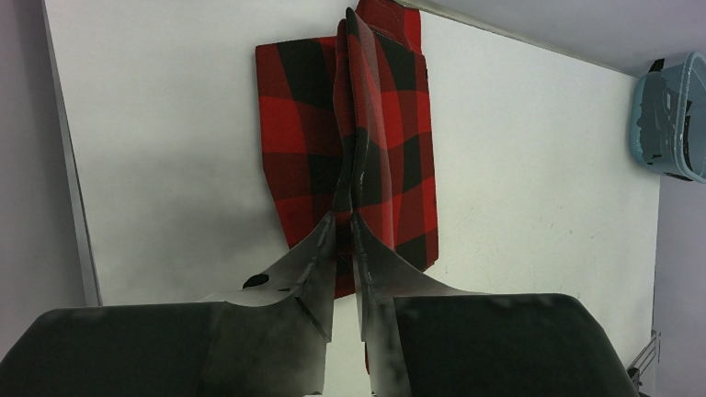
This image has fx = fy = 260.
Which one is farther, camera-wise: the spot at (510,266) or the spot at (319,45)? The spot at (510,266)
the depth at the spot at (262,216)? About 19.4cm
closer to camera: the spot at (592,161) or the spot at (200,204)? The spot at (200,204)
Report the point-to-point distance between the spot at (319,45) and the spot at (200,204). About 13.7cm
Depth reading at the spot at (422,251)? About 23.8cm
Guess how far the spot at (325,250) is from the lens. About 9.5cm
